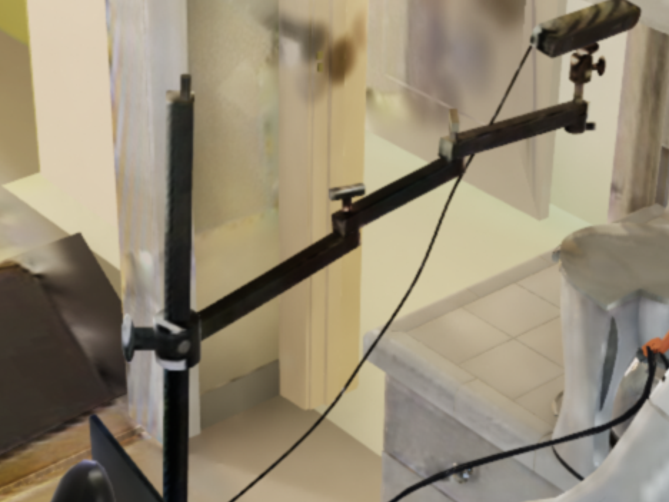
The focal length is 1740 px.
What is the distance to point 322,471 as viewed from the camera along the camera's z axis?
12.332 feet

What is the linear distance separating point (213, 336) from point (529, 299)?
1.30 m

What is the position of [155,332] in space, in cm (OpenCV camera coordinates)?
(-18.1, 8.2, 174.5)

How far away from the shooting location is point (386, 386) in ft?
8.49

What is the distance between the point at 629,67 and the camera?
2826mm

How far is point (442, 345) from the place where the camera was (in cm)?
252.5

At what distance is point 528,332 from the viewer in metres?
2.56

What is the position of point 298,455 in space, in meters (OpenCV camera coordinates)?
(-0.080, 0.447, 3.806)

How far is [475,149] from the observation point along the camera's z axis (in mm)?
1955

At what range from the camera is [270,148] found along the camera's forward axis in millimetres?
3687

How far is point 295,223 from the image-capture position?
3736 millimetres

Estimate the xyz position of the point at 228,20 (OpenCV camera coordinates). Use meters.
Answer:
(-0.213, -0.460, 3.468)

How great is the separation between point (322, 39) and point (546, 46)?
158.4cm

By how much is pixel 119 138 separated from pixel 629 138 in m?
1.15

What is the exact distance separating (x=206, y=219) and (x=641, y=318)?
1.68m

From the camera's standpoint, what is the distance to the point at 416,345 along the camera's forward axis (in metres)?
2.52

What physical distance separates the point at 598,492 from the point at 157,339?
47.3 centimetres

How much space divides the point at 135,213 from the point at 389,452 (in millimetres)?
1145
